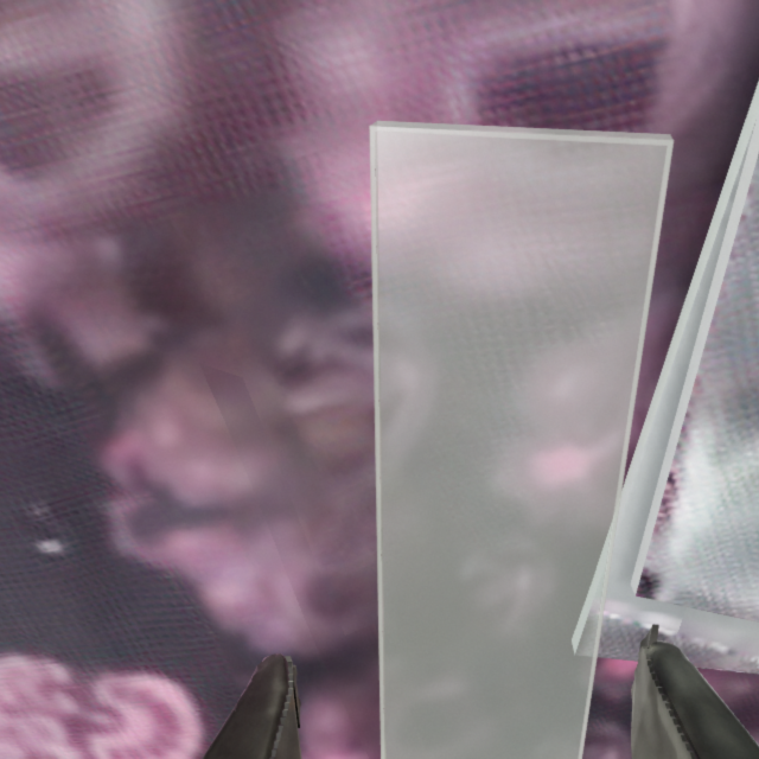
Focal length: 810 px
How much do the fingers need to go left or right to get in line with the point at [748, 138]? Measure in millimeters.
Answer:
23 to the right
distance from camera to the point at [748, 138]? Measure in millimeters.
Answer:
71
